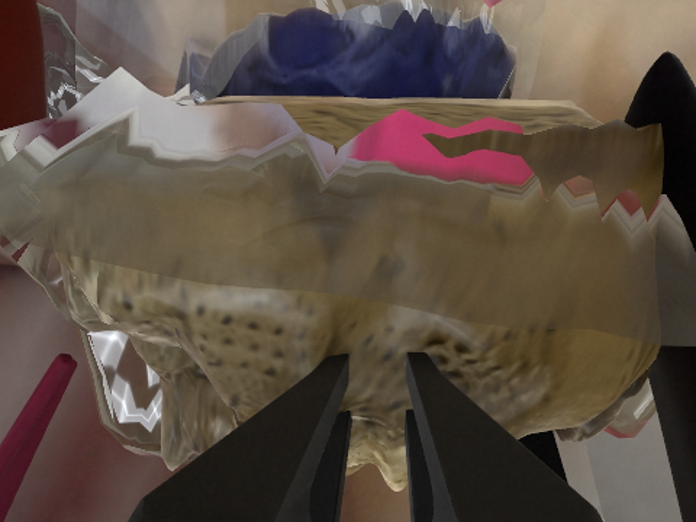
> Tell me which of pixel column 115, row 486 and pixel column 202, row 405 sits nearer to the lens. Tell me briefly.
Pixel column 202, row 405, it seems.
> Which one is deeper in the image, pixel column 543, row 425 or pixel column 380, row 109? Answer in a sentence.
Pixel column 380, row 109 sits farther back.
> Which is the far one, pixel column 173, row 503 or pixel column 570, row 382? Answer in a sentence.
Pixel column 570, row 382 is further.
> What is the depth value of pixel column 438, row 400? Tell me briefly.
Roughly 6.5 cm.
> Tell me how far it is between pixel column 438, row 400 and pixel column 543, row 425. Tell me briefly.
Around 5.5 cm.
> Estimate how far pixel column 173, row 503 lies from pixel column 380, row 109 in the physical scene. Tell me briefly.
Around 11.7 cm, point to point.
